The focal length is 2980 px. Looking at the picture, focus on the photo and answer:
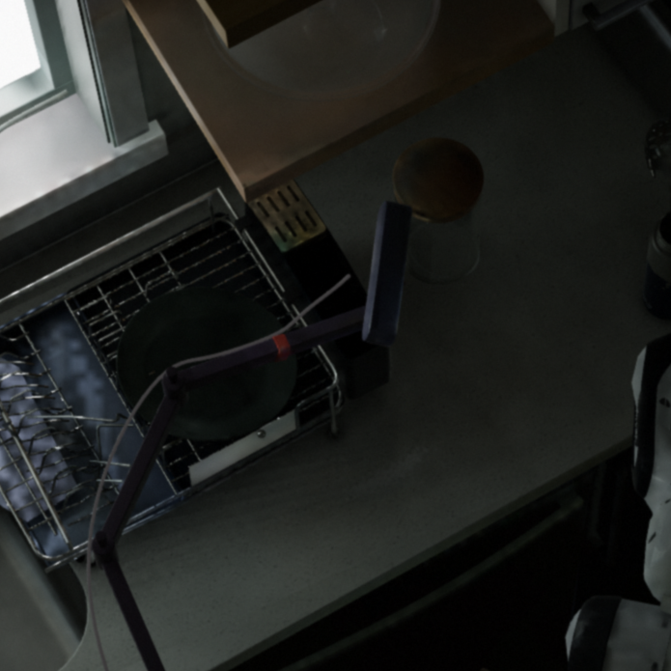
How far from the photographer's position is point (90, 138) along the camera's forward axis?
3892mm

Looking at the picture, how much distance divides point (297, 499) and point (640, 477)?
2.225 ft

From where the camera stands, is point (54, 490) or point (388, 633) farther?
point (388, 633)

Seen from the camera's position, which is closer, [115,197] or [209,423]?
[209,423]

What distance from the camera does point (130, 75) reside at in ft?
12.30

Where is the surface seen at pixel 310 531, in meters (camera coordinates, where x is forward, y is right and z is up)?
(3.821, -0.032, -0.252)

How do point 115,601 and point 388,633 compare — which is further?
point 388,633

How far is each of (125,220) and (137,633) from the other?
84.6cm

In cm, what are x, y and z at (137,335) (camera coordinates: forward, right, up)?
(378.1, -25.1, 0.0)

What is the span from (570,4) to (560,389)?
603mm

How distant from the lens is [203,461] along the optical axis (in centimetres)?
371.3

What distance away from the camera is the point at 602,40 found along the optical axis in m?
4.11

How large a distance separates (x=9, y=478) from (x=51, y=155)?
1.404 feet

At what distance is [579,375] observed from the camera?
153.53 inches

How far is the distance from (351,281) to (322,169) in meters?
0.29

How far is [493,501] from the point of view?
12.563ft

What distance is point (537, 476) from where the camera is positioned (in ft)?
12.60

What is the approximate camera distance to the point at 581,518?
13.298 ft

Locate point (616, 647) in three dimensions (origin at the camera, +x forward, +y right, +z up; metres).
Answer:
(3.142, 0.297, -0.329)

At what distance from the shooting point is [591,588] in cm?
438.2

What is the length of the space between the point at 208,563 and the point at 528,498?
422mm
